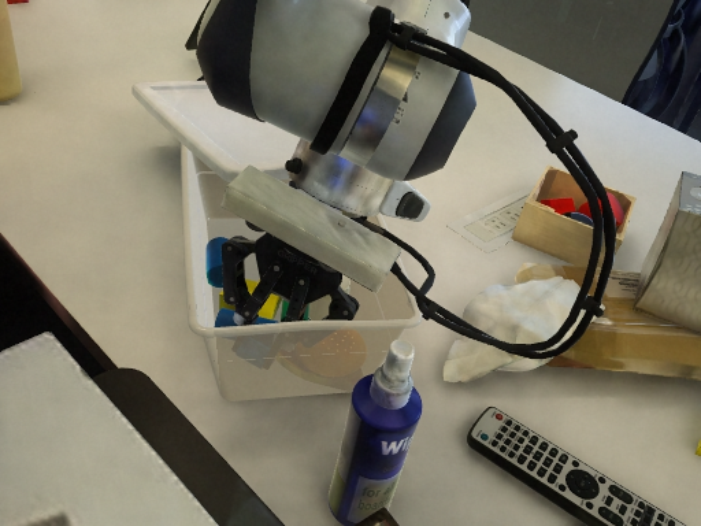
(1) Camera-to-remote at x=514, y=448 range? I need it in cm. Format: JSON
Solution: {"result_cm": 58.5}
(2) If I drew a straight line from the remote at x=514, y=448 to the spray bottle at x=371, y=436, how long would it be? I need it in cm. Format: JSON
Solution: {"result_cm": 19.9}
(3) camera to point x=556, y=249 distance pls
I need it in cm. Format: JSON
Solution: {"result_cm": 86.4}
